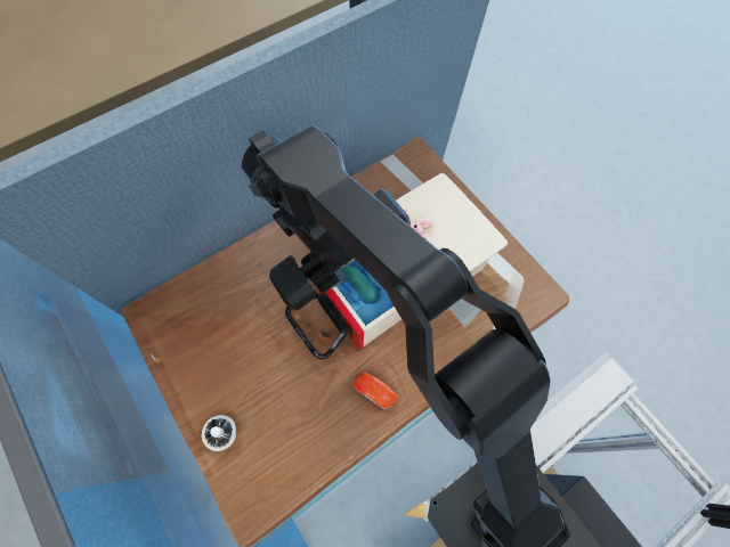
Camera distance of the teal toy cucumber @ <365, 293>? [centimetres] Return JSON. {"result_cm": 65.9}
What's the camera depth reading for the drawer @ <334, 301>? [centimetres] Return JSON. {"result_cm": 62.5}
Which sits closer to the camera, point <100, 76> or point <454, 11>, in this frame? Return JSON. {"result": "point <454, 11>"}
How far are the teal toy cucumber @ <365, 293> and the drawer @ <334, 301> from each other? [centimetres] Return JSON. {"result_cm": 5.6}
